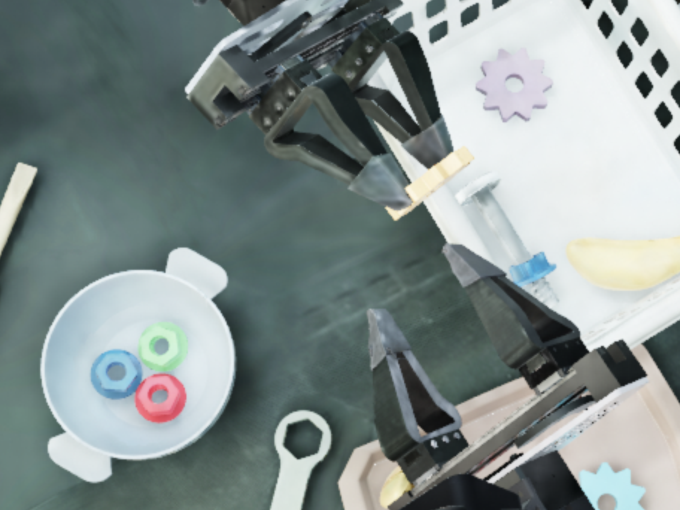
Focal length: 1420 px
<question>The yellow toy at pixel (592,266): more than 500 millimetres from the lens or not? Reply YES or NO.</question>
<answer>YES</answer>
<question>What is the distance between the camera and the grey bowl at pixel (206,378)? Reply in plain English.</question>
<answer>Judging by eye, the grey bowl at pixel (206,378) is 959 millimetres from the camera.</answer>
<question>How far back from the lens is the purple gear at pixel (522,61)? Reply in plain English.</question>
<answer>From the lens, the purple gear at pixel (522,61) is about 981 millimetres away.</answer>
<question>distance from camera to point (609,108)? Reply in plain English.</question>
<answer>The z-distance from the camera to point (609,108) is 981 millimetres.</answer>
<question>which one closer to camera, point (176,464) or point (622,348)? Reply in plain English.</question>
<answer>Between point (176,464) and point (622,348), the one closer to the camera is point (622,348).</answer>
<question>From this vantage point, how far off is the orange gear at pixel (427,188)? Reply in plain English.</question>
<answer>Measured from the camera, the orange gear at pixel (427,188) is 732 millimetres away.</answer>
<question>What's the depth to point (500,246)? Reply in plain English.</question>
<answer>From the lens, point (500,246) is about 965 millimetres away.</answer>
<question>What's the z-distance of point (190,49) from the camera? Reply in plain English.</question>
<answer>Point (190,49) appears at a camera distance of 1009 millimetres.</answer>
